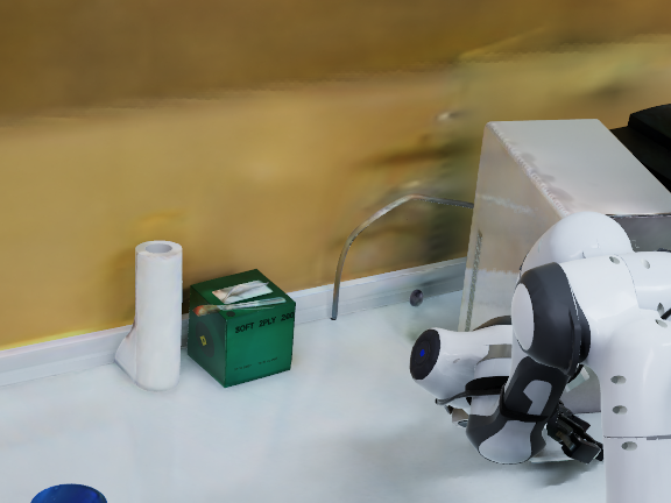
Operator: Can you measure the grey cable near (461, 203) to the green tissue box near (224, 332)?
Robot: About 0.46 m apart.
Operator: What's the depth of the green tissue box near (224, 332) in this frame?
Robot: Close to 2.34 m.
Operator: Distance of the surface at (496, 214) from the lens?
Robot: Roughly 2.33 m.
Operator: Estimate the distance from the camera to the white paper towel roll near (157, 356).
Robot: I'd estimate 2.33 m.
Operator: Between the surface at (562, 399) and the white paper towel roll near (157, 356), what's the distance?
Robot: I get 0.58 m.
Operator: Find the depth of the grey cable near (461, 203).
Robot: 2.56 m from the camera.
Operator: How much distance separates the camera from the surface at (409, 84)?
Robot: Somewhere near 2.51 m.
